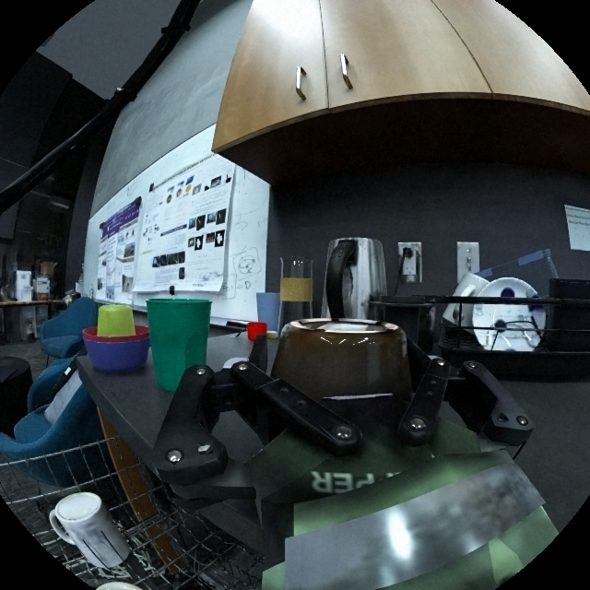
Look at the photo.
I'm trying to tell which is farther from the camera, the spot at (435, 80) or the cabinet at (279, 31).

The cabinet at (279, 31)

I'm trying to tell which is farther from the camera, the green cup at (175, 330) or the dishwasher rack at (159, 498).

The dishwasher rack

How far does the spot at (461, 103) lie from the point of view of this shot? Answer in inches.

Around 11.8 in

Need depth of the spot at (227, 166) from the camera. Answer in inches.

Around 44.9 in

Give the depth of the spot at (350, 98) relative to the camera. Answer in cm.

Around 37.8 cm

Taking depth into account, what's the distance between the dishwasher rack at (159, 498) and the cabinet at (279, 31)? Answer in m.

Around 1.262 m

